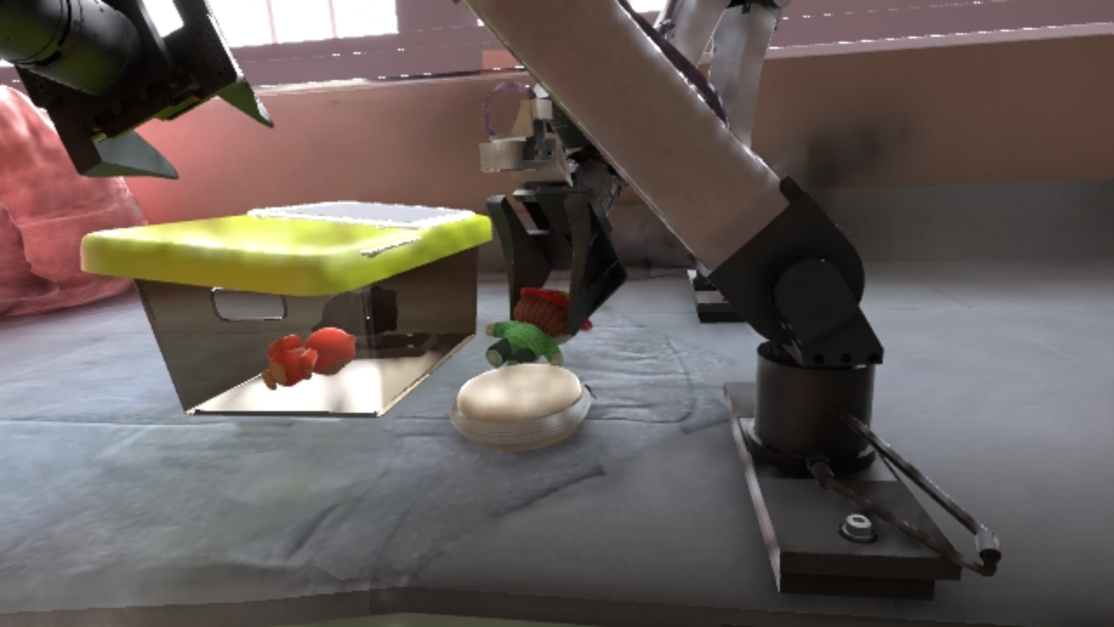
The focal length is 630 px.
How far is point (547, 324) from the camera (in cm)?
55.3
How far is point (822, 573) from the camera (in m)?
0.273
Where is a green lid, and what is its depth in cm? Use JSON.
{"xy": [218, 253], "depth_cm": 41.5}
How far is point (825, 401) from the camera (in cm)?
32.9
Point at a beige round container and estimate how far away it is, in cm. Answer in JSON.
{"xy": [524, 413], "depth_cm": 42.2}
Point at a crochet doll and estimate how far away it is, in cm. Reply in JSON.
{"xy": [542, 335], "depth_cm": 55.4}
